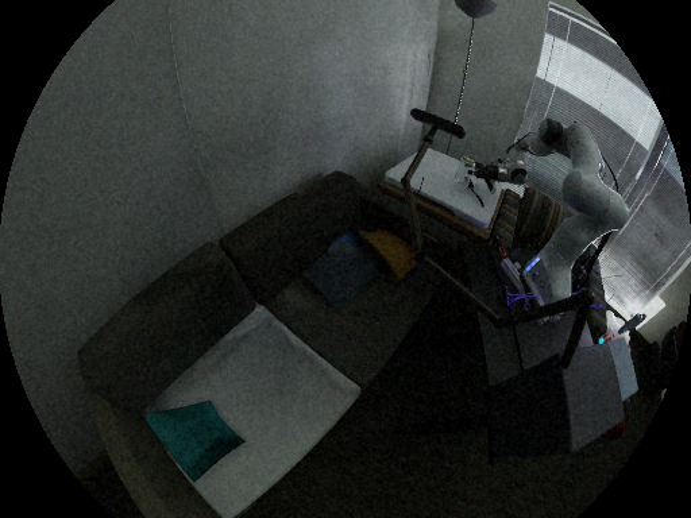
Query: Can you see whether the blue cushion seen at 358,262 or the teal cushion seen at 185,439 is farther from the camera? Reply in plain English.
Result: Seen from the camera, of the blue cushion seen at 358,262 and the teal cushion seen at 185,439 the further one is the blue cushion.
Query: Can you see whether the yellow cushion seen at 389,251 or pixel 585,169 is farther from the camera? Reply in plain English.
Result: Seen from the camera, of the yellow cushion seen at 389,251 and pixel 585,169 the further one is the yellow cushion seen at 389,251.
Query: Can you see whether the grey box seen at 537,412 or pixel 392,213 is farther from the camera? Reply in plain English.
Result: Seen from the camera, of the grey box seen at 537,412 and pixel 392,213 the further one is pixel 392,213.
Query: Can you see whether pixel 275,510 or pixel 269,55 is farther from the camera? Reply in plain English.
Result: Seen from the camera, of pixel 275,510 and pixel 269,55 the further one is pixel 275,510.
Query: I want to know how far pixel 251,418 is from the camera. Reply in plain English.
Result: The distance between the lens and pixel 251,418 is 25.1 in.
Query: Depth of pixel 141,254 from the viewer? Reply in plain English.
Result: Pixel 141,254 lies at roughly 22.7 in from the camera.
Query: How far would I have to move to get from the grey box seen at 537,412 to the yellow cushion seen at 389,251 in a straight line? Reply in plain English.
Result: The actual distance between the grey box seen at 537,412 and the yellow cushion seen at 389,251 is close to 31.5 in.
